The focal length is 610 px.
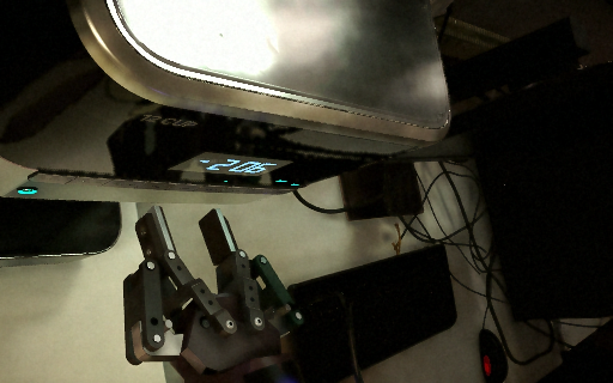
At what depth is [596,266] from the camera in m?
1.284

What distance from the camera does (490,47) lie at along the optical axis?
131.7 cm

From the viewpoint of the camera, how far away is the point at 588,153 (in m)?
1.286

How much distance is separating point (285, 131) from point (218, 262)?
0.243 m

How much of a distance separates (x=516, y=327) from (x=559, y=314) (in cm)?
11.1

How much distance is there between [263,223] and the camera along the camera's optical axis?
2.915 ft

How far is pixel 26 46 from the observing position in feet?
0.600

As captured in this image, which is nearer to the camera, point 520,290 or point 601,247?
point 601,247

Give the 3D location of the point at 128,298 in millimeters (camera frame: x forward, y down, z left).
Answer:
(379, 66, 110)

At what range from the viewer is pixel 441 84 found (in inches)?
11.85

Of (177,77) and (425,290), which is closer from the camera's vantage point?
(177,77)

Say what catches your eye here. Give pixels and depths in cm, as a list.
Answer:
- black computer mouse [493, 363]: 123.4 cm

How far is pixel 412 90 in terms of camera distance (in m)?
0.278

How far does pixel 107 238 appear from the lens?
1.633ft

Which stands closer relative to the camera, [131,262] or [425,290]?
[131,262]

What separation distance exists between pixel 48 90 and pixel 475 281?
1.238 meters

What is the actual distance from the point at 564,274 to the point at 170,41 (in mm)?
1316

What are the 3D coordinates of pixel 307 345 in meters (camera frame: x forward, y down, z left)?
(0.860, 0.216, -0.001)
